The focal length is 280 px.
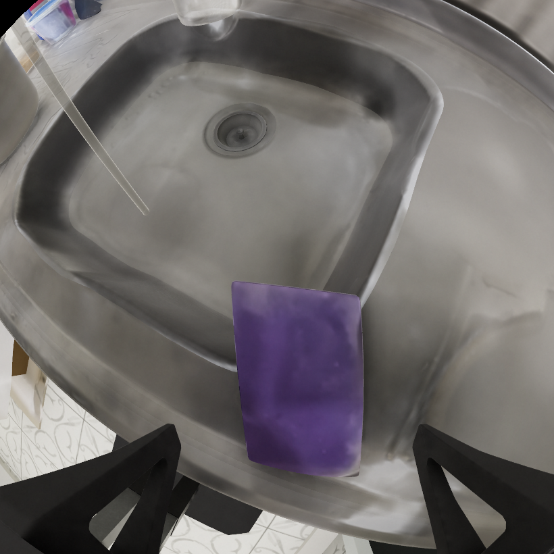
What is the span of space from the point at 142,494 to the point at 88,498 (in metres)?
0.04

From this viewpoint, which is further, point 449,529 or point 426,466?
point 426,466

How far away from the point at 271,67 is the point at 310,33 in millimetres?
80

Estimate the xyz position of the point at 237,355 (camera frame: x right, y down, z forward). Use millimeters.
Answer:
(-23, 44, 153)

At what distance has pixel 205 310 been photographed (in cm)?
26.3

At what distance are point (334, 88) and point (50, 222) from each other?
402 mm

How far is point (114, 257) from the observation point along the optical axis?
28.7 centimetres

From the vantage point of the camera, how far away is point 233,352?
0.20 m

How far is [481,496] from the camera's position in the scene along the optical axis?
43 millimetres

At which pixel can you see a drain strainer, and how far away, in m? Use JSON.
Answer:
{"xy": [247, 124], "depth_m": 0.347}

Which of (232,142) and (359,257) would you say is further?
(232,142)

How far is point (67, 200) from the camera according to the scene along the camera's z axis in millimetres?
306

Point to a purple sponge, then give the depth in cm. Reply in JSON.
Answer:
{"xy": [300, 393], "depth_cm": 14.6}

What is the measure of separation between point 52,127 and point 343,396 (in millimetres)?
436

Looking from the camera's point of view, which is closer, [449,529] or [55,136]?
[449,529]

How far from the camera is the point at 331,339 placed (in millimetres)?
150

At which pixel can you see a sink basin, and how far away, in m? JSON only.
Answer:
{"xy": [249, 46], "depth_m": 0.289}

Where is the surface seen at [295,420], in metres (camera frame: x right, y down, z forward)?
(0.009, 0.082, 0.144)

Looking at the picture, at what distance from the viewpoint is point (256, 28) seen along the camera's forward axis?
0.26m

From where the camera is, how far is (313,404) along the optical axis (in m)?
0.14
